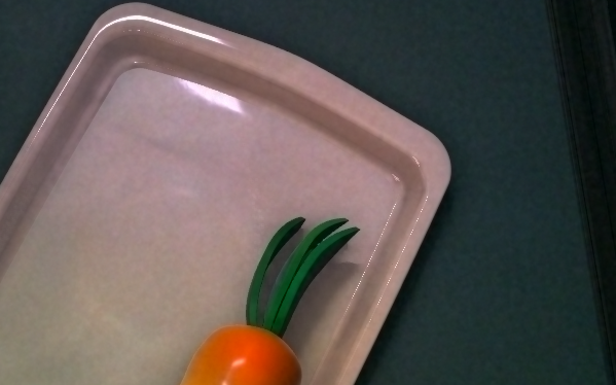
Measured point to point, point (168, 89) and the orange toy carrot at (236, 361) are 0.132 m apart.
Measured point to point, point (209, 88) and point (447, 184) are 0.100 m apart.
Measured point to point, point (408, 203) and point (347, 127) are 0.038 m apart.
Measured point to point, point (447, 48) and point (123, 267) are 0.155 m apart.
The camera is separated from point (447, 48) by 1.154 m.
In this image, the depth of the orange toy carrot at (236, 361) is roughly 1.058 m.
Seen from the camera, point (123, 267) lies at a depth of 1.111 m.
Seen from the camera, point (408, 203) lies at a depth of 1.123 m.
